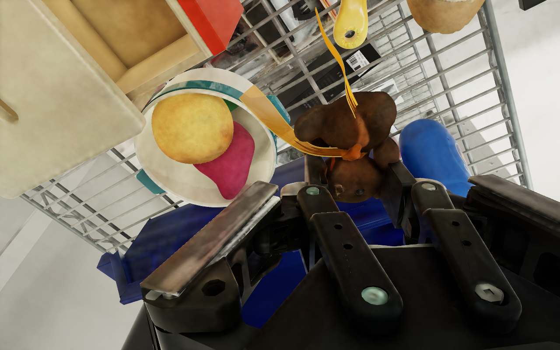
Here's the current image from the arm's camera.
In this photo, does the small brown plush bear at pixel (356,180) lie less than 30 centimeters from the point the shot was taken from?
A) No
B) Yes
B
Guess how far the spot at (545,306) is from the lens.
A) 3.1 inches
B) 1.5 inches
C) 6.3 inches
A
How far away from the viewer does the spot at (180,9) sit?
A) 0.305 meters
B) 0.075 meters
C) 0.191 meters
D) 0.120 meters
C
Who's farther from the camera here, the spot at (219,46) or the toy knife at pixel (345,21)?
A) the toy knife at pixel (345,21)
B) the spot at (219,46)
A
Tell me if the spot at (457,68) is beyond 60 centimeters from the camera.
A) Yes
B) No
A
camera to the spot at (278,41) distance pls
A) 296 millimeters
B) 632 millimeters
A
